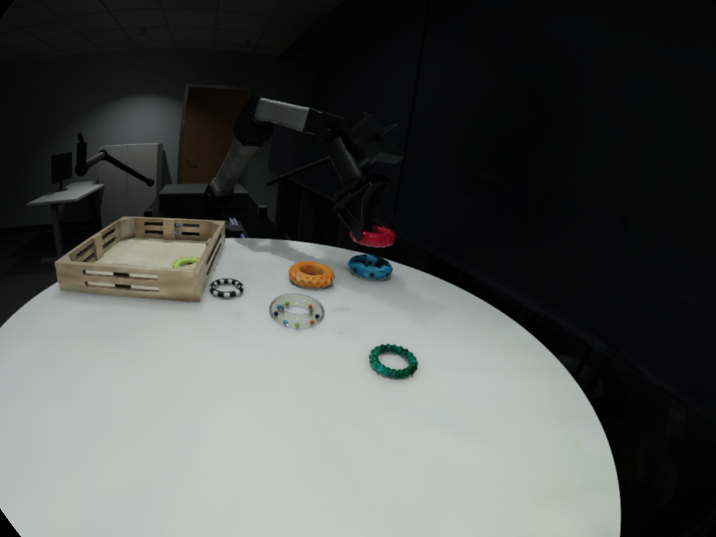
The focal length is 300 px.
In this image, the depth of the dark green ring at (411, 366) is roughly 364 millimetres.
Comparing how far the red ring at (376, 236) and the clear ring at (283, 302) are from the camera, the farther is the red ring.
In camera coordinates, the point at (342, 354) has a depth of 383 millimetres.
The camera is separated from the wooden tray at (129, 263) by 482 millimetres.
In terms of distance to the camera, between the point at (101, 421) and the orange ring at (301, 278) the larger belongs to the orange ring at (301, 278).
